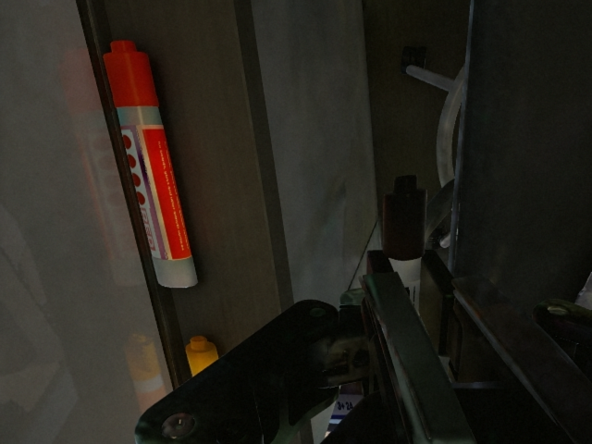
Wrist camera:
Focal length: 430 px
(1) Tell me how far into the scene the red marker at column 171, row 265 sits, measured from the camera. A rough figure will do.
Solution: approx. 23 cm
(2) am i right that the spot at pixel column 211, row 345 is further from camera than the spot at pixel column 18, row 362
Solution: yes
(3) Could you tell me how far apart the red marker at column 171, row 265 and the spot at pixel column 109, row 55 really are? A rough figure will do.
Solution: approx. 11 cm
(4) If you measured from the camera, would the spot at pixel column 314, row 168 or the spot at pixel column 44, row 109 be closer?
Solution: the spot at pixel column 44, row 109
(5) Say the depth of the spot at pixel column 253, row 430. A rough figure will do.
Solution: approx. 8 cm
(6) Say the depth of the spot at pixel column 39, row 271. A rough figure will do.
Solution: approx. 17 cm
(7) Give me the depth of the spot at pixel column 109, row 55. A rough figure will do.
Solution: approx. 20 cm
